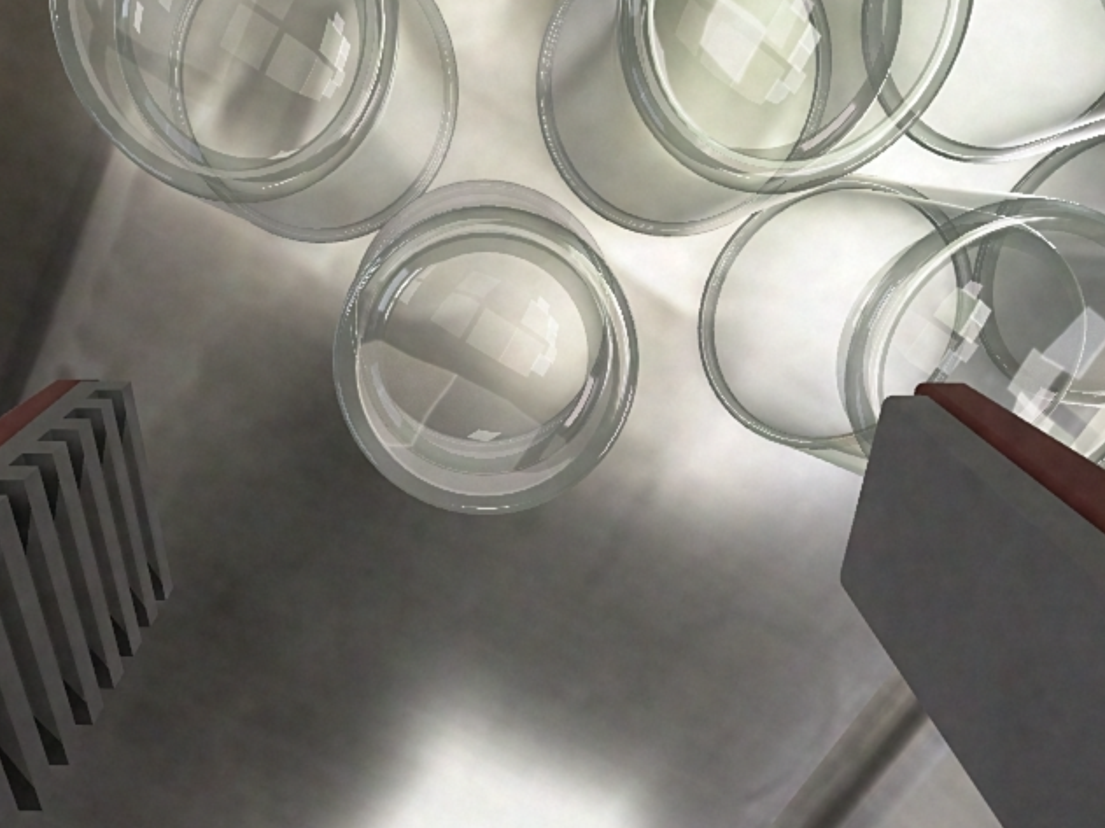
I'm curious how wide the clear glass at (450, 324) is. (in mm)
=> 39 millimeters.
